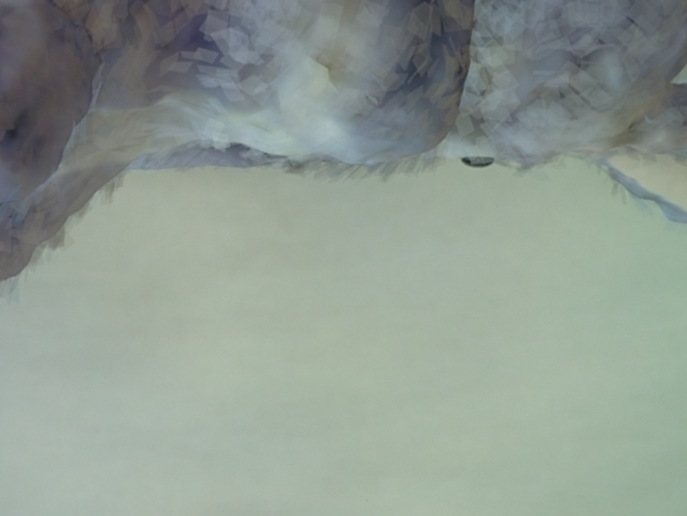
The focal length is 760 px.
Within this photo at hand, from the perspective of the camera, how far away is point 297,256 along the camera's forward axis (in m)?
0.35

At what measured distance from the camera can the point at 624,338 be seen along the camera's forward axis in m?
0.47

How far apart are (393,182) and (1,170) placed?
0.22 m

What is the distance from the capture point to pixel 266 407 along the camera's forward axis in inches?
17.56

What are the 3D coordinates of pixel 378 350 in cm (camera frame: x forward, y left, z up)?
(42.7, -2.0, -5.2)

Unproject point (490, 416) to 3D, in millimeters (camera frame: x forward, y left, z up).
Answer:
(511, -99, -106)

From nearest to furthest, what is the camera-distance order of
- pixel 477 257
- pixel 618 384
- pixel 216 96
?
pixel 216 96 → pixel 477 257 → pixel 618 384

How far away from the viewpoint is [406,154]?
0.19m

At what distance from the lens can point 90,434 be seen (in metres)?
0.43

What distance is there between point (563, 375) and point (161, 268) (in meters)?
0.28

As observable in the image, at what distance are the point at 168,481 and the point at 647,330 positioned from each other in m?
0.32

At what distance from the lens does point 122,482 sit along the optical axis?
1.564 ft

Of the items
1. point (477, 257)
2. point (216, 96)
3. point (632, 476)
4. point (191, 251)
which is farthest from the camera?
point (632, 476)

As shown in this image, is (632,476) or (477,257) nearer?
(477,257)

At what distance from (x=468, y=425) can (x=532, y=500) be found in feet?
0.55

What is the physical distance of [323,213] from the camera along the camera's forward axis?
0.34 m

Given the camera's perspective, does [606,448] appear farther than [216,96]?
Yes

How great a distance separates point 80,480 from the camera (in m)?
0.46

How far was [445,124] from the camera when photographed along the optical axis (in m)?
0.18

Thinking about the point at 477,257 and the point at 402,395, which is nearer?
the point at 477,257

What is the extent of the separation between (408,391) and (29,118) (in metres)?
0.37

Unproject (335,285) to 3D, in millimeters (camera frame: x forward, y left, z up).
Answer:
(377, 4, -14)

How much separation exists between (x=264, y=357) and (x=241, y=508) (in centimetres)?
18.1
